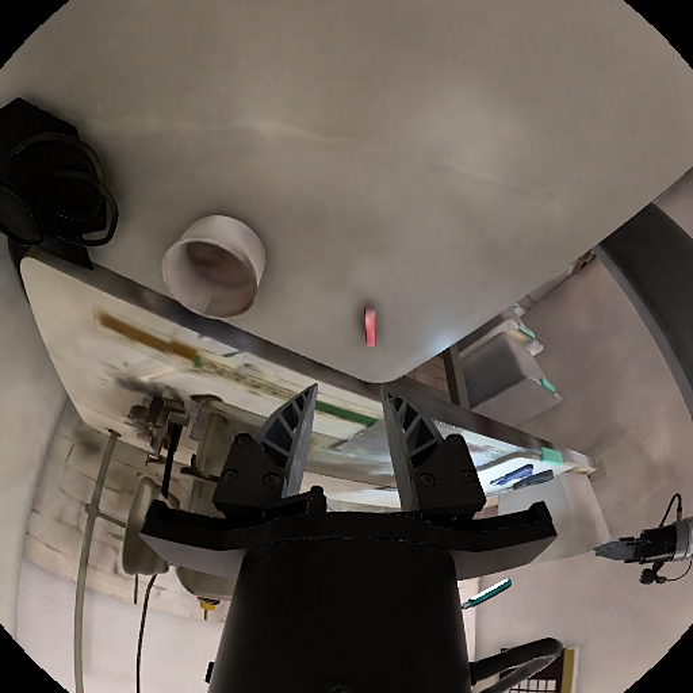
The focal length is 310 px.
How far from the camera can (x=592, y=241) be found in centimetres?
15.1

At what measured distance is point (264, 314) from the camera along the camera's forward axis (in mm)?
225

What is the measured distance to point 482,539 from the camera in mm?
73

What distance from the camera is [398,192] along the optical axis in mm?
147

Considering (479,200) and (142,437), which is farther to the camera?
(142,437)

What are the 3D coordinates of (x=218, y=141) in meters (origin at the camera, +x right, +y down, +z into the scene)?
(-0.066, -0.106, 0.124)

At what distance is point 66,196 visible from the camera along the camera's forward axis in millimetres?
122

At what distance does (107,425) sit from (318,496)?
0.60 m

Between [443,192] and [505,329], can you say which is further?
[505,329]

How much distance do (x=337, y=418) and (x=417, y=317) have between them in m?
0.16

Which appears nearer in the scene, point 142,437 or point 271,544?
point 271,544

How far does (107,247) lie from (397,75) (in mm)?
219

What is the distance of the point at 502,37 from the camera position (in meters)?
0.07

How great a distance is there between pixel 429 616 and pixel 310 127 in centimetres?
18.3

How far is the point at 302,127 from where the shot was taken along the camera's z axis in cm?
12.1

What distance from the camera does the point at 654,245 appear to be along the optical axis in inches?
7.61

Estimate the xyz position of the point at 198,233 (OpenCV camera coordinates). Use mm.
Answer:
(-79, -61, 143)
